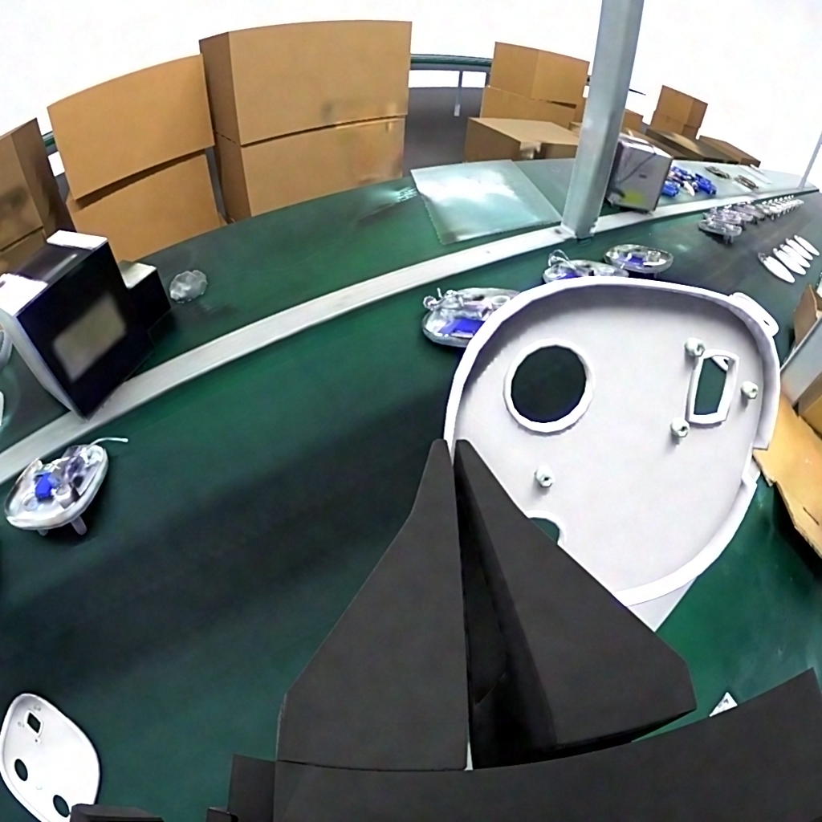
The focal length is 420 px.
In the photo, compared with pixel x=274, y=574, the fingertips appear higher.
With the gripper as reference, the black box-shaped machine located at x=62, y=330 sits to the left.
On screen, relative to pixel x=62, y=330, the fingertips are lower.
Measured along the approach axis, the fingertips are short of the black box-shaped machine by 183 millimetres.
